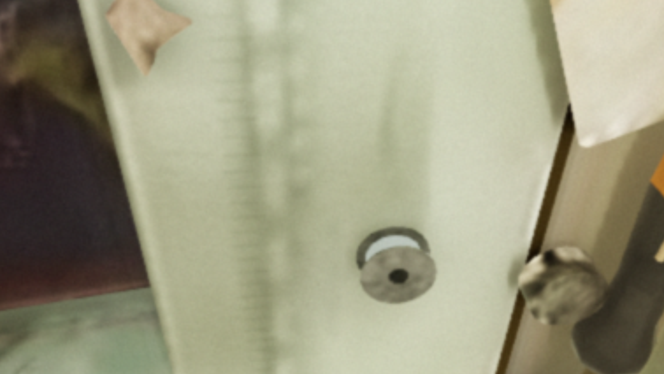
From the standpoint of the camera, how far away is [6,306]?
76.2 cm

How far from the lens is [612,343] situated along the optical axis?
177mm

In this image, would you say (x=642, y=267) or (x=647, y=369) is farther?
(x=647, y=369)

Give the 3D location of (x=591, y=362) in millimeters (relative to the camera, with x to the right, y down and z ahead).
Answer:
(79, 53, 183)

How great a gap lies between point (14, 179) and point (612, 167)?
0.649 meters

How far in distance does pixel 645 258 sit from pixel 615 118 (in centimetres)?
4.6

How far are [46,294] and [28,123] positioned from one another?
24.0cm

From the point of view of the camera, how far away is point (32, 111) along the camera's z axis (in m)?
0.621

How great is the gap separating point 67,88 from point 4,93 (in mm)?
61

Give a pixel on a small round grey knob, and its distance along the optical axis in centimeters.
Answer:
(571, 278), 17.0 centimeters

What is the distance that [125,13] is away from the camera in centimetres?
12.4

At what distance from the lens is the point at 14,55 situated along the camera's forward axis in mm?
588

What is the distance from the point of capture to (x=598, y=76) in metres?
0.134

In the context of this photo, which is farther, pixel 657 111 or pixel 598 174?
pixel 598 174

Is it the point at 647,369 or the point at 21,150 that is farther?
the point at 21,150

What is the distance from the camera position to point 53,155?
65.1 centimetres

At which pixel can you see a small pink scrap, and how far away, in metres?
[134,21], 0.124 metres

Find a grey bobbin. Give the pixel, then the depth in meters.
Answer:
(383, 276), 0.169 meters

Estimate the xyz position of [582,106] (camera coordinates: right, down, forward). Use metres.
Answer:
(0.057, -0.018, 0.139)

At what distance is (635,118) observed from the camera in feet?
0.459
